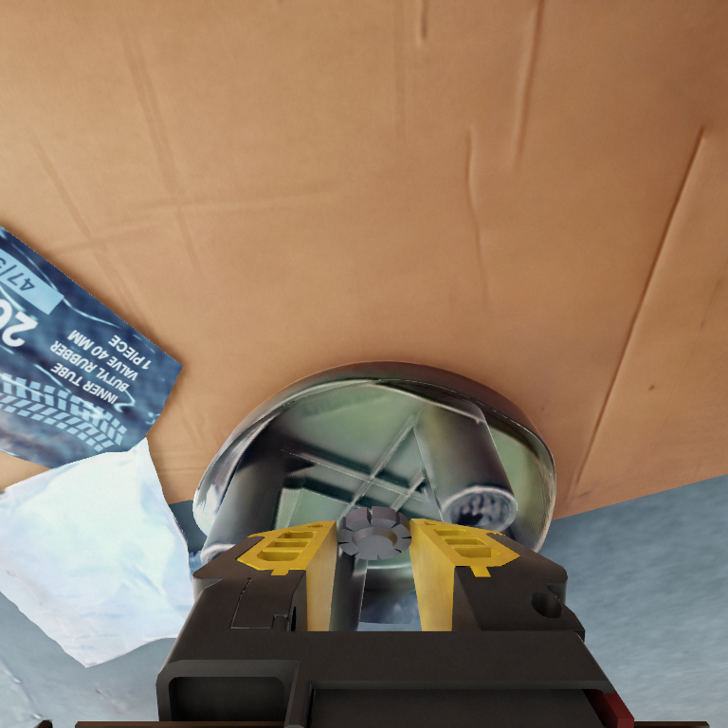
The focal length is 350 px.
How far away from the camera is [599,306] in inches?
10.69

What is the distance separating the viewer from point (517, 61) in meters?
0.194

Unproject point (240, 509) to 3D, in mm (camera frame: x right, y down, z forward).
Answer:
(-96, 113, 275)

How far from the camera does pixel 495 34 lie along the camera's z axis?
188 millimetres

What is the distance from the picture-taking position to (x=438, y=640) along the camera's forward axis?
2.33 inches

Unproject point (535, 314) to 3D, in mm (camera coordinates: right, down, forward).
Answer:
(132, -38, 273)

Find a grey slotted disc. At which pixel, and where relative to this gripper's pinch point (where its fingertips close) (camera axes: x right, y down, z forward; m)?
(379,531), offset (0.002, -0.007, -0.009)

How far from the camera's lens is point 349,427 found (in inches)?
12.54

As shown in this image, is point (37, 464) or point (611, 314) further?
point (37, 464)

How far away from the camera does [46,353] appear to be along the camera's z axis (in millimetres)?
260

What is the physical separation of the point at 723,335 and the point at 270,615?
390 millimetres

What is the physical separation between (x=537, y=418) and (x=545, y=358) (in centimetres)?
6.5

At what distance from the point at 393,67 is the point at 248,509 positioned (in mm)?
306

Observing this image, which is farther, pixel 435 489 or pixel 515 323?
pixel 515 323

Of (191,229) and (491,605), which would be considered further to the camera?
(191,229)

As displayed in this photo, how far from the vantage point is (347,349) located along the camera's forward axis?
28.3cm

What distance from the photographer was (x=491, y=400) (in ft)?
0.902

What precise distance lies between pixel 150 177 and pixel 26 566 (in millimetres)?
459
